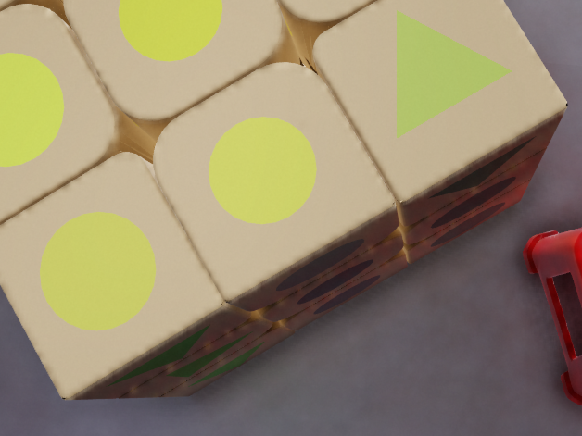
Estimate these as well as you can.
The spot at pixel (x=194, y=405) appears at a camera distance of 25.5 centimetres.
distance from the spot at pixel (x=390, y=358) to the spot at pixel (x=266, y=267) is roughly 9.0 centimetres
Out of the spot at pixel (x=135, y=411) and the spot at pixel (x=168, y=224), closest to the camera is the spot at pixel (x=168, y=224).
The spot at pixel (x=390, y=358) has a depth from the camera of 25.1 centimetres.
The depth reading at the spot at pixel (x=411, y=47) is 17.0 centimetres.
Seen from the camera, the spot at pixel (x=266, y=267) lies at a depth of 16.8 centimetres.
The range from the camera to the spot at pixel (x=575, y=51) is 25.6 centimetres.
